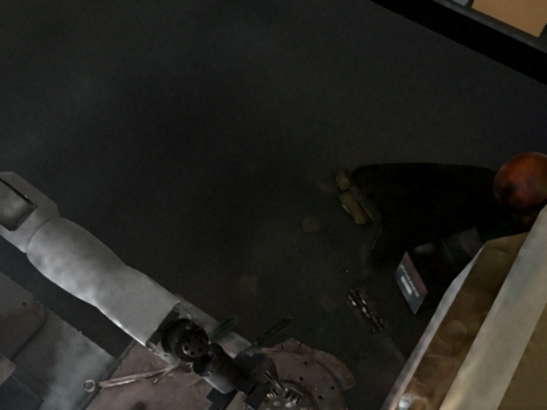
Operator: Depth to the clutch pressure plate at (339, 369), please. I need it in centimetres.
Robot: roughly 143 cm
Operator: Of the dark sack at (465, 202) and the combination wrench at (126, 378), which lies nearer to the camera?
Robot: the combination wrench
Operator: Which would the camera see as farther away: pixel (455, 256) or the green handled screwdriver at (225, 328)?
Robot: pixel (455, 256)
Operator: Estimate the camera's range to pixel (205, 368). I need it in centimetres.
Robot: roughly 101 cm
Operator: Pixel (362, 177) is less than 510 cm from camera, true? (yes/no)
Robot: yes
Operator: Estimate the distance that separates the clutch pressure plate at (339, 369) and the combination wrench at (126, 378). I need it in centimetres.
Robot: roughly 52 cm
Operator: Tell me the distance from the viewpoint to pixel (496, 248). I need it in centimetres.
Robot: roughly 145 cm
